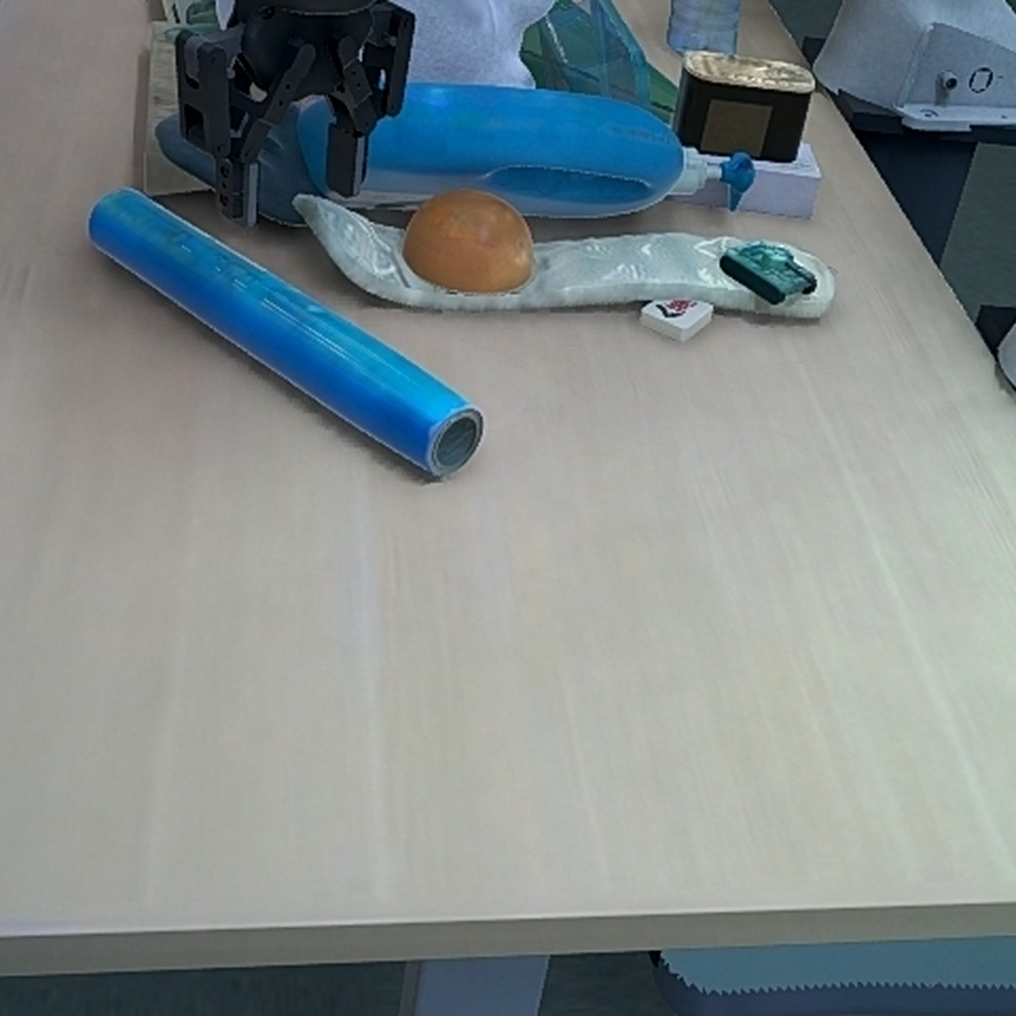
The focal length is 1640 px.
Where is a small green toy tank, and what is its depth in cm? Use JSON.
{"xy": [758, 259], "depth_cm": 109.5}
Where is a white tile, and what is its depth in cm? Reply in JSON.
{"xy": [688, 320], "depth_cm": 106.5}
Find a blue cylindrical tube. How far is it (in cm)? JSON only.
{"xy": [172, 267], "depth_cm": 94.9}
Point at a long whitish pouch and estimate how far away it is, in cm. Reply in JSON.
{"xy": [377, 244], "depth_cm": 103.4}
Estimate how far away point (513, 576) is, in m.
0.837
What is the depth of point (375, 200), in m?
1.111
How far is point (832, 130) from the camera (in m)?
1.413
